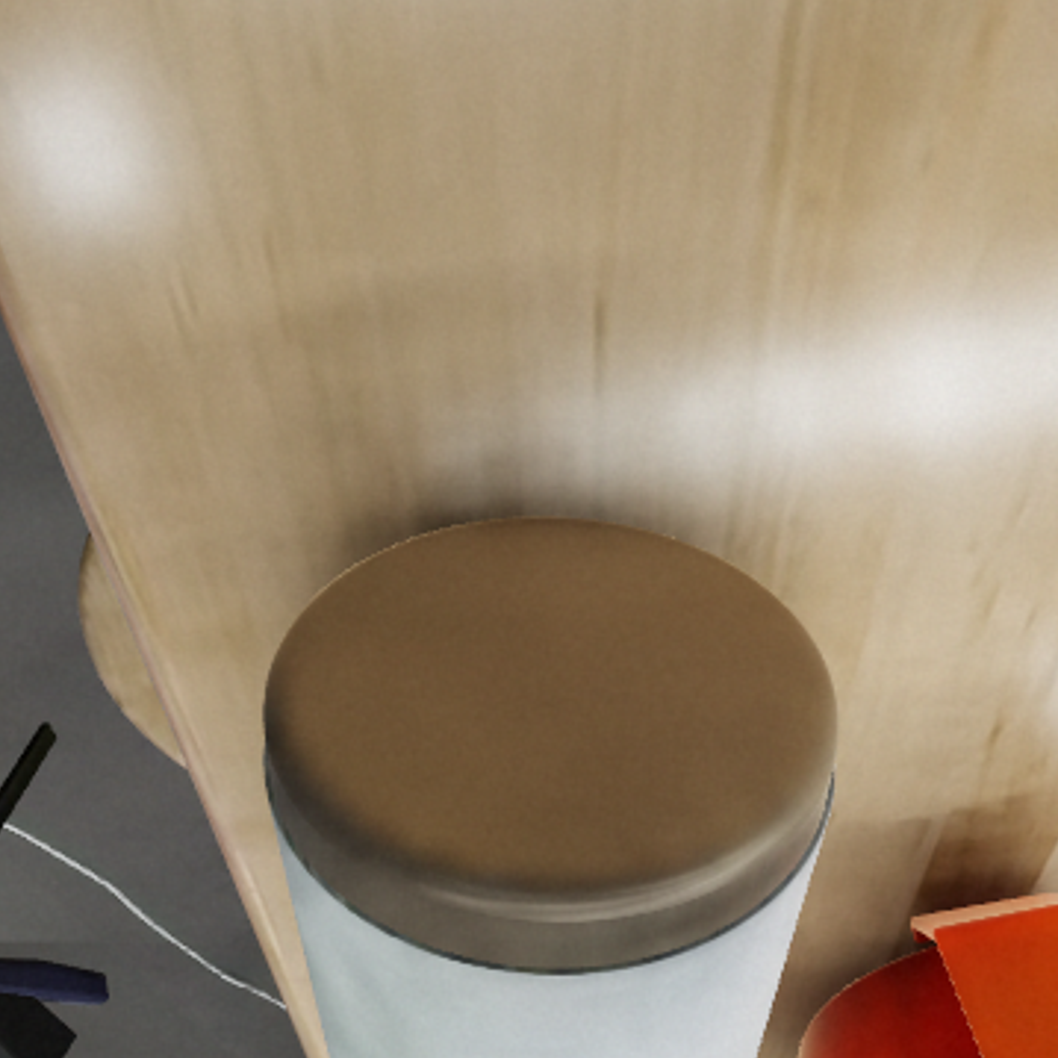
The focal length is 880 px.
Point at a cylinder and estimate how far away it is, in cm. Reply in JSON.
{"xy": [484, 915], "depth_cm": 8.0}
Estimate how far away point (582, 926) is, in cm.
8.0
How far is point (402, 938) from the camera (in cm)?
8.6
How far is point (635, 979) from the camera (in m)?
0.085
